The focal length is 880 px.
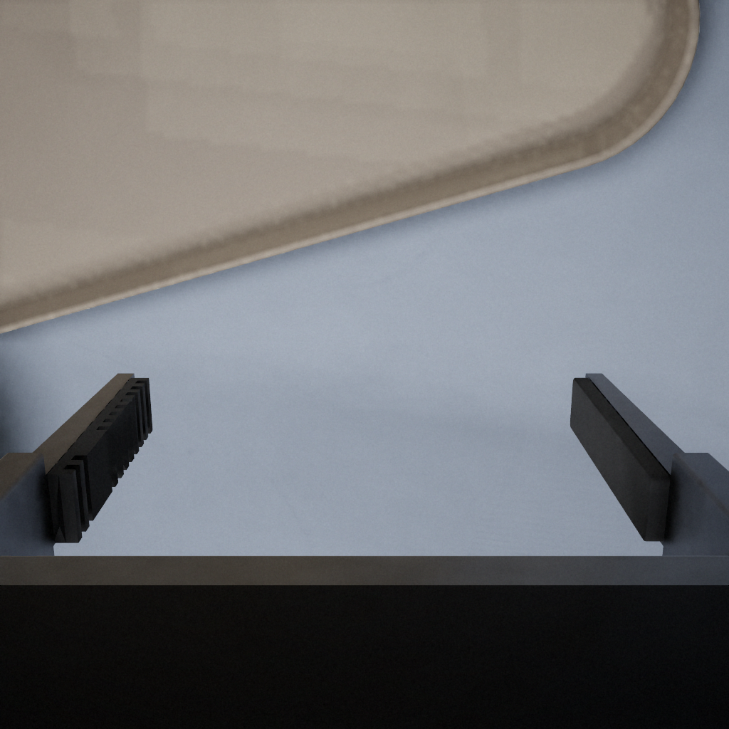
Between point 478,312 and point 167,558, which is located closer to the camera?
point 167,558

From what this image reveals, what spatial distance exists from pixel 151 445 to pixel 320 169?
0.429ft

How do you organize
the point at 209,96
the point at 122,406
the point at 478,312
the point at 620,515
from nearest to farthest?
the point at 122,406, the point at 209,96, the point at 478,312, the point at 620,515

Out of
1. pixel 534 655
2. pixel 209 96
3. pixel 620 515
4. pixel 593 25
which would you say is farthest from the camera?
pixel 620 515

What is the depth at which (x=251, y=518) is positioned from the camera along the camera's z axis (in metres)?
0.34

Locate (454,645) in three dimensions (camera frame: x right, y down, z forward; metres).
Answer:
(0.007, 0.022, 0.069)

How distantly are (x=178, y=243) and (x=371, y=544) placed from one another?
13.9 centimetres

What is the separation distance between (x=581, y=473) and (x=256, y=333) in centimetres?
12.3

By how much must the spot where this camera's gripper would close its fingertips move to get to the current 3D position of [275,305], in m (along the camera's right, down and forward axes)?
(-0.028, -0.028, 0.097)

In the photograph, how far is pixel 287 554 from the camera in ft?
1.14

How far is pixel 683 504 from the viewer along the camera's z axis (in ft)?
0.44

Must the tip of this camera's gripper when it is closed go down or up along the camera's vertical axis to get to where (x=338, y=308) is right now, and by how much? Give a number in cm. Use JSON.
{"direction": "up", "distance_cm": 2.6}

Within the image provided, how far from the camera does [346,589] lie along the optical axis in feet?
0.25

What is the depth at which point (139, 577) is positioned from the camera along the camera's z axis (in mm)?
78

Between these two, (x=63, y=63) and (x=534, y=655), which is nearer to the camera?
(x=534, y=655)

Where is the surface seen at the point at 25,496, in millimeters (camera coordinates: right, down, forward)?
(-50, 20, 130)

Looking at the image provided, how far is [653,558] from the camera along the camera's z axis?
3.22 inches

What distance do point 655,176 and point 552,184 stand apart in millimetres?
28

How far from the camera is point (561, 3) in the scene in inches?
8.89

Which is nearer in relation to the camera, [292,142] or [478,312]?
[292,142]

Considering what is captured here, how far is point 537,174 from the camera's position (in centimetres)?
23.8

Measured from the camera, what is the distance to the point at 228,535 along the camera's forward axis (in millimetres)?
348

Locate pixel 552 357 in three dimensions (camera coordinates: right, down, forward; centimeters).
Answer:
(6.1, -0.2, 28.4)

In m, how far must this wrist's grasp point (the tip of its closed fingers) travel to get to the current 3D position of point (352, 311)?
0.10

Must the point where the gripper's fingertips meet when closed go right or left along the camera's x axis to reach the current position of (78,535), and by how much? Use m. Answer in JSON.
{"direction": "left", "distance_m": 0.045}

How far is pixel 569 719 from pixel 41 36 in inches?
9.75

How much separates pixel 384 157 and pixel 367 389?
0.08m
